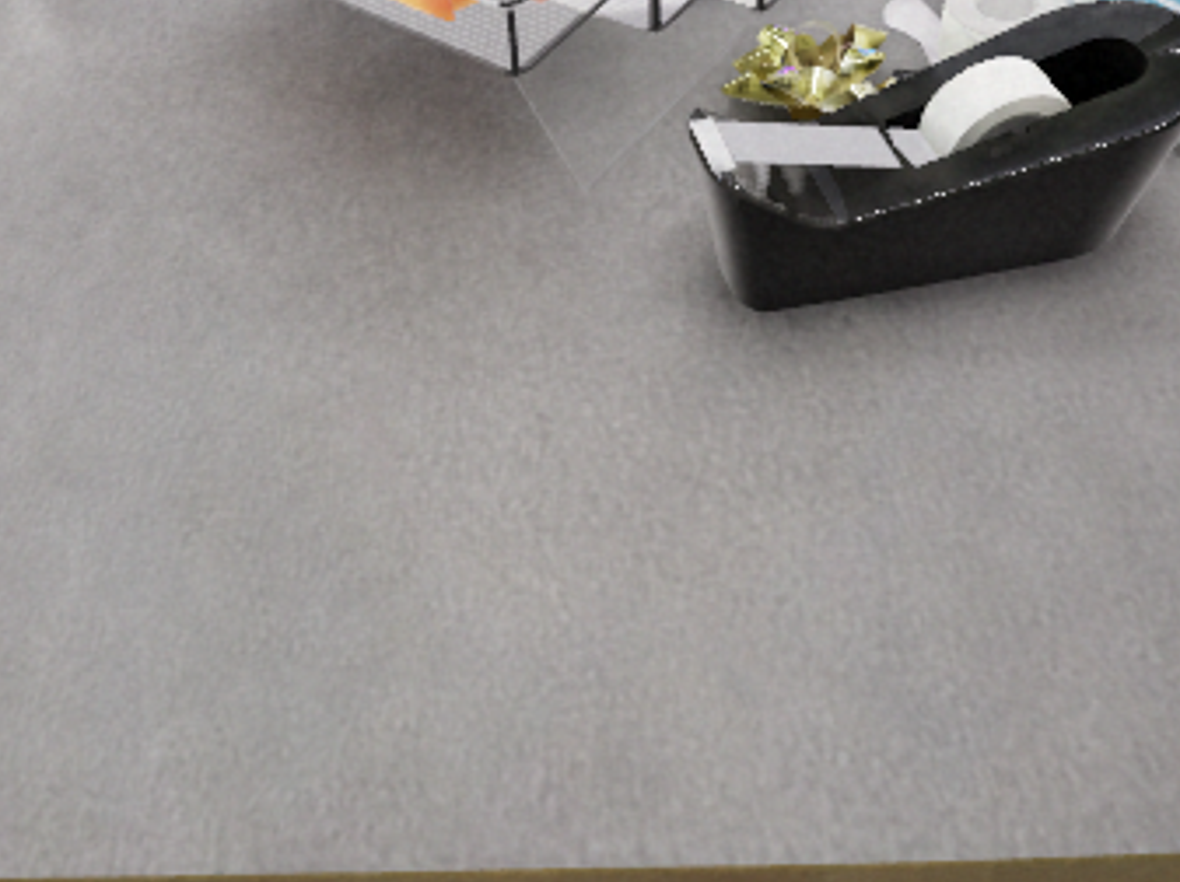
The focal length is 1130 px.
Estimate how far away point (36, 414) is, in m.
0.405
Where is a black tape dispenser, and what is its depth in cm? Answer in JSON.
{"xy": [793, 187], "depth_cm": 35.9}
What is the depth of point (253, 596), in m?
0.346
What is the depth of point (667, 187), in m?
0.432
